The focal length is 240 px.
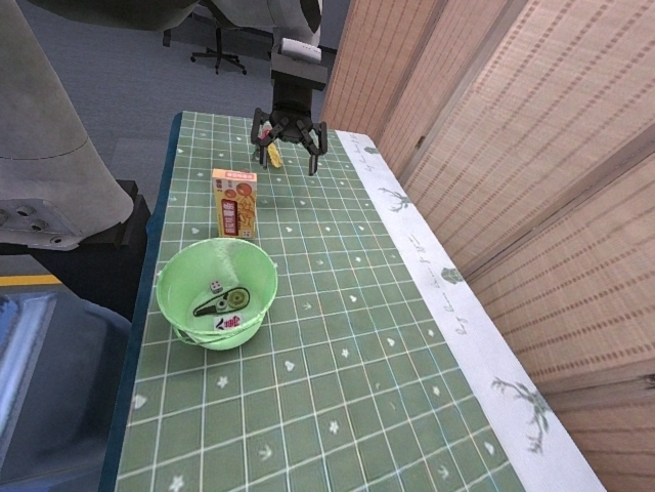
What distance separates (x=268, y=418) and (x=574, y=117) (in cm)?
95.5

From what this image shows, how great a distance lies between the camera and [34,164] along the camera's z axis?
0.311 meters

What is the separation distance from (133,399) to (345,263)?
405 mm

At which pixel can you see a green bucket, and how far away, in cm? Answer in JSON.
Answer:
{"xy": [252, 271], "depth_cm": 40.5}

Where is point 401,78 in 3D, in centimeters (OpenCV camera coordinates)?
(34.9, -78.7, 110.6)

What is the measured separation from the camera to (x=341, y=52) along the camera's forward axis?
1.293 m

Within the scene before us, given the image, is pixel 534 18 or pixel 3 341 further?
pixel 534 18

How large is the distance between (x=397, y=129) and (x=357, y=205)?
2.061 ft

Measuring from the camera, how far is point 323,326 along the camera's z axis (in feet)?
1.417

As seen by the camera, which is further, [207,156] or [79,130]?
[207,156]

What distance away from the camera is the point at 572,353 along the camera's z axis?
1.774ft

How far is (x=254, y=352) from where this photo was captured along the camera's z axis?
0.375 m

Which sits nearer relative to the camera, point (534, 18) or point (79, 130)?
point (79, 130)

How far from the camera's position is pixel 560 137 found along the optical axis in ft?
2.085

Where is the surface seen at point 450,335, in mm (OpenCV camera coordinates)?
(257, 187, 491)

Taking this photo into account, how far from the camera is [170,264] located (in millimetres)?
314

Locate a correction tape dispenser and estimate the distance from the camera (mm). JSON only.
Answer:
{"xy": [214, 304], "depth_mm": 388}

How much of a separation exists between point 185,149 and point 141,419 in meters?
0.615

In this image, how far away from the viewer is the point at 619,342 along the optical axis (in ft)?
1.545
